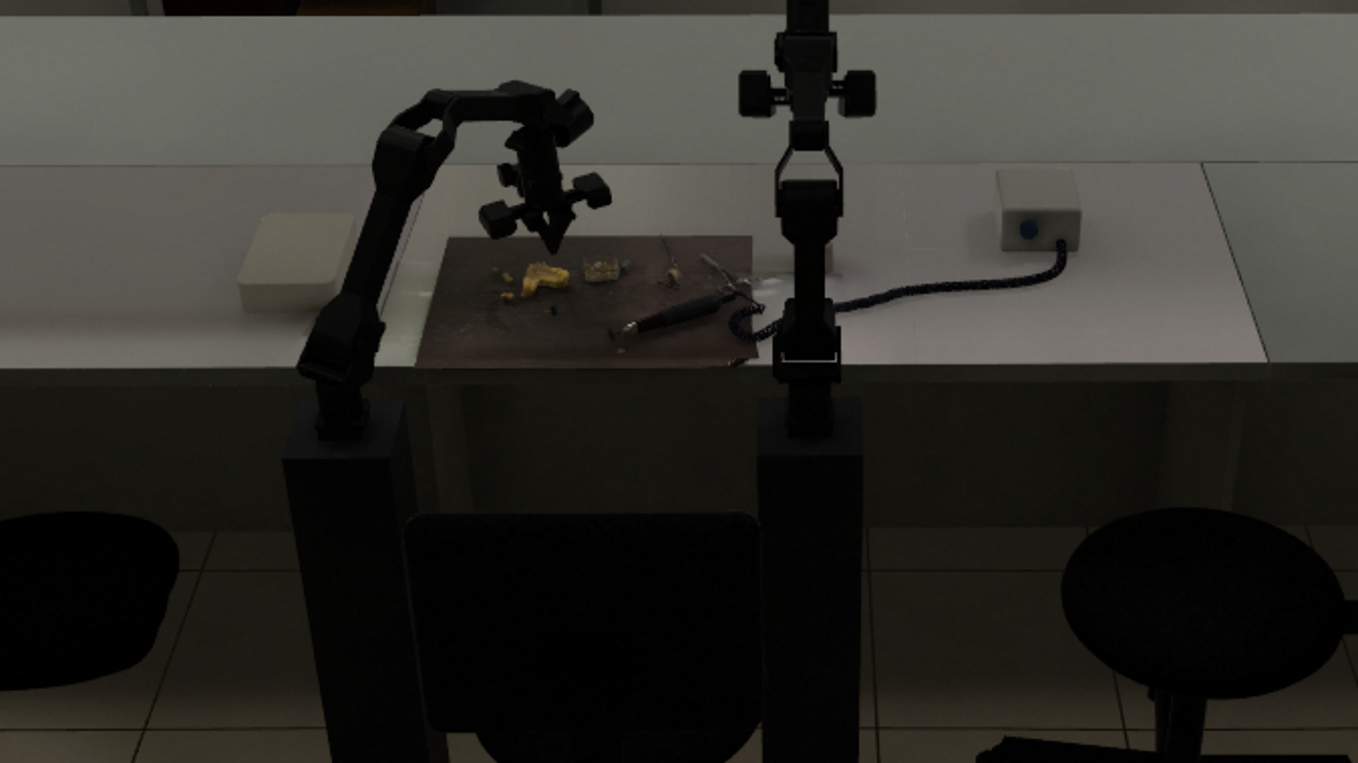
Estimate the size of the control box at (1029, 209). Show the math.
Real span ≈ 14.0 cm
Opposite edges: (993, 209), (1081, 209)
Apparent span = 1081 - 993 = 88 px
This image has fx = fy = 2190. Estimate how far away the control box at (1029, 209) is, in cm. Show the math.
Depth = focal length * real span / apparent span = 2190 * 14.0 / 88 = 348.4 cm
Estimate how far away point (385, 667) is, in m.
3.054
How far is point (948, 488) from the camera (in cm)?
391.8
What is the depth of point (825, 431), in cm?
289.3
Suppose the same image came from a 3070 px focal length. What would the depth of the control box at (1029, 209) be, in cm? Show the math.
Depth = focal length * real span / apparent span = 3070 * 14.0 / 88 = 488.4 cm
